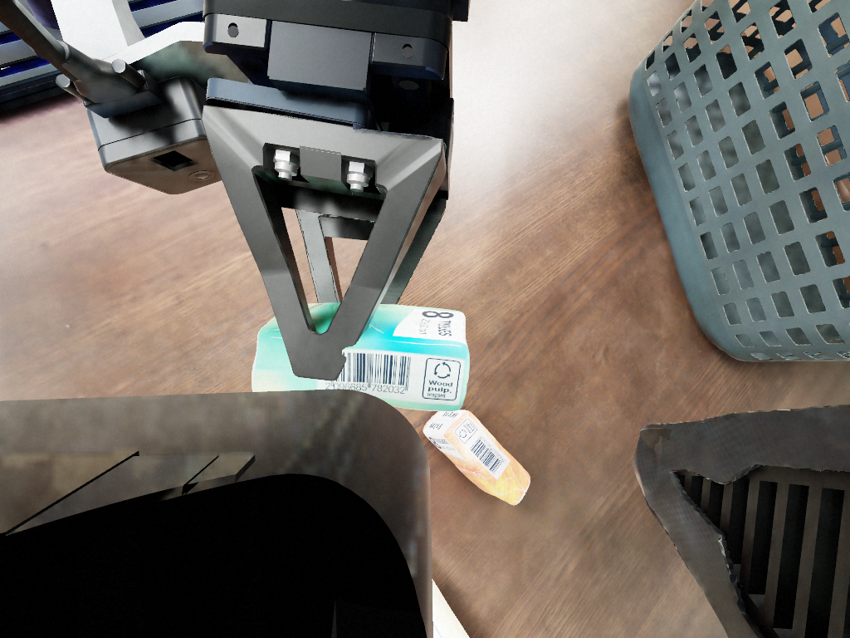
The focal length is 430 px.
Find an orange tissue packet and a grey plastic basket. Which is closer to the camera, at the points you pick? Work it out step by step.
Orange tissue packet: pixel (473, 461), depth ≈ 28.7 cm
Grey plastic basket: pixel (754, 312), depth ≈ 46.3 cm
Compare the depths: 28.7 < 46.3
Closer: orange tissue packet
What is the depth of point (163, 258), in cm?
29.0
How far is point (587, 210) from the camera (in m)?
0.443
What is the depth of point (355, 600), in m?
0.029
